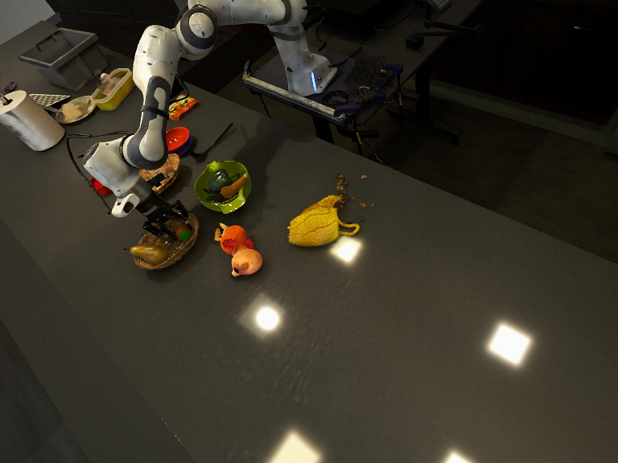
Between the yellow plastic container at <105, 104> and the yellow knitted bag at <316, 232>, which is nearer the lens?
yellow knitted bag
Depth-wise, how much farther is the spot at <27, 430> than the spot at <453, 27>? In feet, please. Number only.
3.3
Has the gray plastic crate at <63, 48> got more than 20 feet of space between it and the camera? Write 1 for yes and 0 for no.
0
Is the camera more than 2 feet away from the white paper towel roll at <22, 114>? Write 1 for yes and 0 for no.
1
